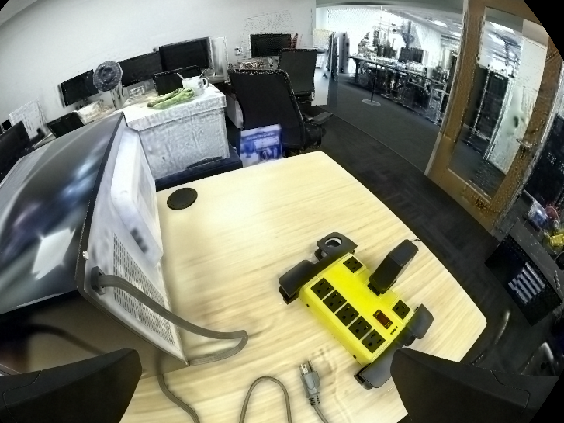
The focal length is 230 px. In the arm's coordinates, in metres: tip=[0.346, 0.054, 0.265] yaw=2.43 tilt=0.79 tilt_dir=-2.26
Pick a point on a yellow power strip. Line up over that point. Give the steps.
Yellow power strip: pixel (341, 284)
Spot straight below the gripper: (272, 394)
Offset right in the image ≈ 0.112 m
Offset up in the image ≈ 0.157 m
Image right, in the arm's axes = (cos(yaw), sin(yaw)) = (cos(2.43), sin(2.43)) = (-0.757, 0.653)
Image up, in the arm's axes = (-sin(yaw), cos(yaw)) = (-0.653, -0.757)
Move = offset right × image right + offset up × image up = 0.112 × (-0.757, 0.653) + 0.157 × (-0.653, -0.757) = (-0.187, -0.046) m
Target = tip + move = (0.346, 0.054) + (-0.187, -0.046) = (0.159, 0.008) m
Distance to move = √((-0.187)² + (-0.046)²) = 0.193 m
Lined up before the move (within 0.02 m)? 0.193 ≥ 0.02, so no
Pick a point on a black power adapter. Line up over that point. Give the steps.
Black power adapter: pixel (391, 263)
Spot straight below the gripper: (272, 394)
Offset right in the image ≈ 0.171 m
Offset up in the image ≈ 0.149 m
Image right, in the arm's axes = (cos(yaw), sin(yaw)) = (cos(2.43), sin(2.43)) = (-0.757, 0.653)
Image up, in the arm's axes = (-sin(yaw), cos(yaw)) = (-0.653, -0.757)
Move = offset right × image right + offset up × image up = 0.171 × (-0.757, 0.653) + 0.149 × (-0.653, -0.757) = (-0.227, -0.001) m
Target = tip + move = (0.346, 0.054) + (-0.227, -0.001) = (0.119, 0.053) m
Distance to move = √((-0.227)² + (-0.001)²) = 0.227 m
Lined up before the move (within 0.02 m)? 0.227 ≥ 0.02, so no
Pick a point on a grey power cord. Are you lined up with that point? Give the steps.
Grey power cord: pixel (170, 317)
Spot straight below the gripper: (272, 394)
Offset right in the image ≈ -0.092 m
Offset up in the image ≈ 0.061 m
Image right, in the arm's axes = (cos(yaw), sin(yaw)) = (cos(2.43), sin(2.43)) = (-0.757, 0.653)
Image up, in the arm's axes = (-sin(yaw), cos(yaw)) = (-0.653, -0.757)
Move = offset right × image right + offset up × image up = -0.092 × (-0.757, 0.653) + 0.061 × (-0.653, -0.757) = (0.030, -0.106) m
Target = tip + move = (0.346, 0.054) + (0.030, -0.106) = (0.376, -0.052) m
Distance to move = √(0.030² + (-0.106)²) = 0.110 m
Lined up (within 0.02 m)? 0.110 ≥ 0.02, so no
